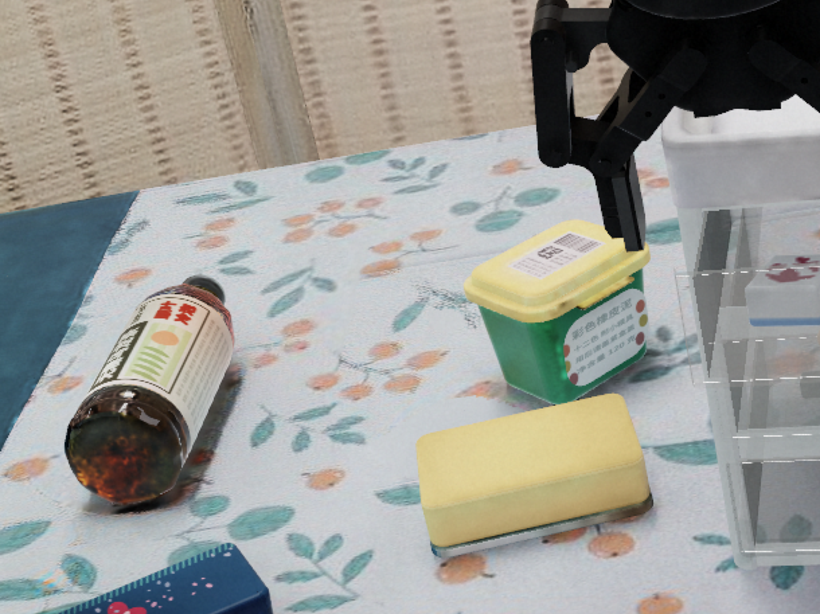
Input: Does the width of the brown bottle seen at (148, 426) exceed 30 mm? Answer yes or no.
Output: Yes
Input: Longest side of the yellow sponge seen at (554, 468) — how long? Tell me briefly.
Output: Looks like 110 mm.
Input: What's the distance to the yellow sponge seen at (554, 468) from the camera position? Tell me briefly.
Output: The yellow sponge seen at (554, 468) sits about 882 mm away.
Input: Can you tell how far the brown bottle seen at (148, 426) is from the camera? Tell me briefly.
Output: It's about 958 mm away.
